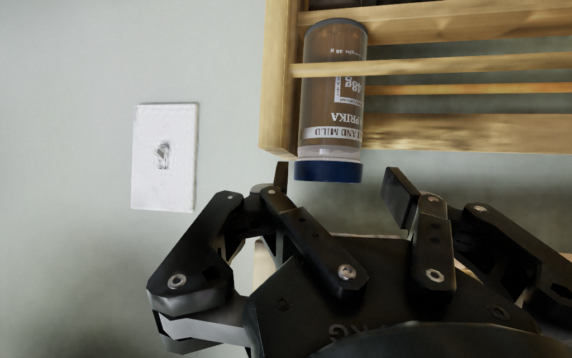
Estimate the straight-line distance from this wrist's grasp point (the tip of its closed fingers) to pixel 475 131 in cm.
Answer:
13.1

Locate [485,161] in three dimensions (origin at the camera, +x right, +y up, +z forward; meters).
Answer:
(0.166, 0.014, 0.215)

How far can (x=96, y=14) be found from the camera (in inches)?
11.37

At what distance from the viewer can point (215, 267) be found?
0.263ft

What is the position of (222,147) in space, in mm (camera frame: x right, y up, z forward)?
(-64, 31, 259)

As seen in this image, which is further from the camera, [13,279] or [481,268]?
[13,279]

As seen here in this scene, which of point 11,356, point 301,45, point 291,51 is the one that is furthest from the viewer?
point 11,356

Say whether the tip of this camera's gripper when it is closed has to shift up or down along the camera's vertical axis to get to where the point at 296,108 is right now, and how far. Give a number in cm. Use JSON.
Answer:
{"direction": "up", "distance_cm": 4.8}

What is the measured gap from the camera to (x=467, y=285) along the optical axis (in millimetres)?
82

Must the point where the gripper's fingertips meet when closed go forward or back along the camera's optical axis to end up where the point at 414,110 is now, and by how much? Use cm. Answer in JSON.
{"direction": "forward", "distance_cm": 5.3}

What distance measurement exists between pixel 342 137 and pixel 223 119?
0.465 feet

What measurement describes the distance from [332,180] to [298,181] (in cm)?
8.6

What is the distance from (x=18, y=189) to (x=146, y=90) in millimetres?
201

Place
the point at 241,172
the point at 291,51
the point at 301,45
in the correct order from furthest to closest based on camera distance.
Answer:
the point at 241,172 → the point at 301,45 → the point at 291,51

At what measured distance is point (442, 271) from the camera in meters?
0.08

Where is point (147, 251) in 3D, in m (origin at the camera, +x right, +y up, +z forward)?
(-0.146, -0.077, 0.273)

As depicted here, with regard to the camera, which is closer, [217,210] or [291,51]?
[217,210]

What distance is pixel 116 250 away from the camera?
28.1 cm

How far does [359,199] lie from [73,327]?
343 mm

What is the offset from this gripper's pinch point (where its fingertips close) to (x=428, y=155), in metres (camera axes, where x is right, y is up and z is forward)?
(0.091, 0.017, 0.051)

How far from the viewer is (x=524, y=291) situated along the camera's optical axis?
89 millimetres

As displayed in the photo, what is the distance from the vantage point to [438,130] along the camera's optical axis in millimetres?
214

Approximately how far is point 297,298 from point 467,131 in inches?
8.32

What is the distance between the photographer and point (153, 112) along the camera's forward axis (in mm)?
268

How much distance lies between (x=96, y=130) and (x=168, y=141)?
94 millimetres

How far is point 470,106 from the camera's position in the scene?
0.715 ft
